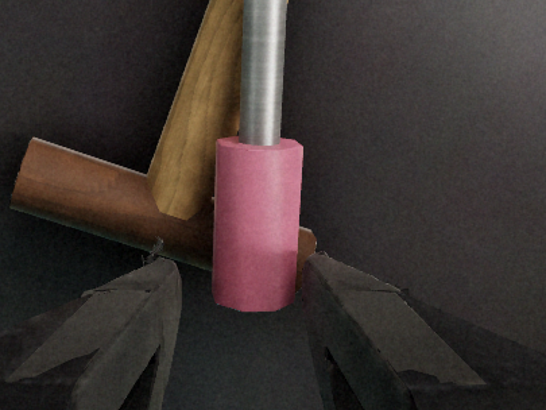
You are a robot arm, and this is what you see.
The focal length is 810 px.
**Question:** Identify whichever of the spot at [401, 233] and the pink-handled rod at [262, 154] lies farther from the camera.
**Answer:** The spot at [401, 233].

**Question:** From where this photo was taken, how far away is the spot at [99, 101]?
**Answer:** Around 0.172 m.

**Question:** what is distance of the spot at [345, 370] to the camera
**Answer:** Around 0.123 m.

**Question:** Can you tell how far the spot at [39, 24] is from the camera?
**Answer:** Around 0.165 m.

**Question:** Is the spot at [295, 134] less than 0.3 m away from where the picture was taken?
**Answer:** Yep.

